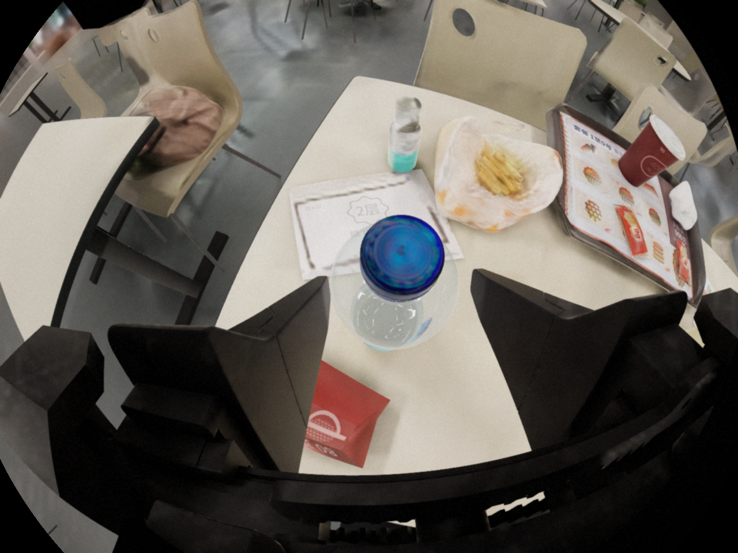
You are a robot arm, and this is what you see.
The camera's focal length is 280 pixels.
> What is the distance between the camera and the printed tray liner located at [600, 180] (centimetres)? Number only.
33.7
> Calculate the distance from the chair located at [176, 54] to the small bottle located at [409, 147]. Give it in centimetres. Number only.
94.9
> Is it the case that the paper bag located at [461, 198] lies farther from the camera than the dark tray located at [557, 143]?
no
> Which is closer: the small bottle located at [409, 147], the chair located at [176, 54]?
small bottle
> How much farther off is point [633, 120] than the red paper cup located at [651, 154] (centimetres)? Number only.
11.0
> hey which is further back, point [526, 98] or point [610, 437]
point [526, 98]
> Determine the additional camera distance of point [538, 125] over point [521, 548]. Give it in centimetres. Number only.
57.8
